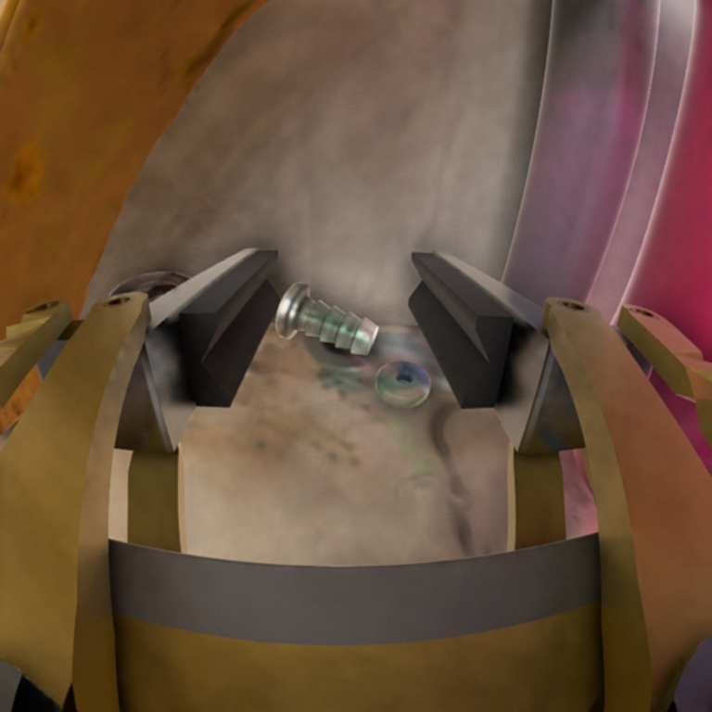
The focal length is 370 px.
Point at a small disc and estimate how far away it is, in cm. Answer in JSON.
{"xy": [410, 379], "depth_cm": 12.0}
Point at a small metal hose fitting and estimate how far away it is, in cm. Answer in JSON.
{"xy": [289, 322], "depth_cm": 12.8}
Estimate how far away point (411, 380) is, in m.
0.120
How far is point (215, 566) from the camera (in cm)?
1.8
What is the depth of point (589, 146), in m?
0.071
